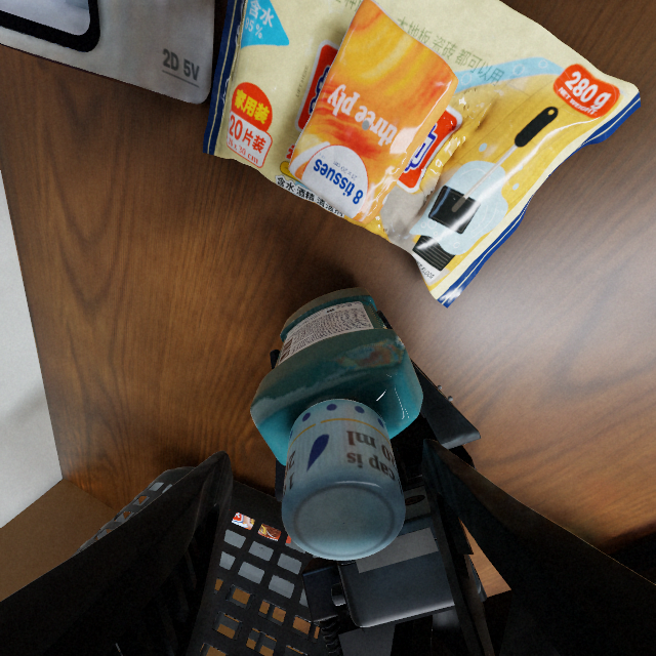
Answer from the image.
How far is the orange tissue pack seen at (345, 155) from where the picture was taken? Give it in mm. 142
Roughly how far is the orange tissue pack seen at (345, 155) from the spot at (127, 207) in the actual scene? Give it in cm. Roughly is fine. 24
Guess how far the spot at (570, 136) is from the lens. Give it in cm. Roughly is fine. 13
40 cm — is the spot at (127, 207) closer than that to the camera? yes
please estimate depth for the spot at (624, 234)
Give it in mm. 178
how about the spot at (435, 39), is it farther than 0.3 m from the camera no
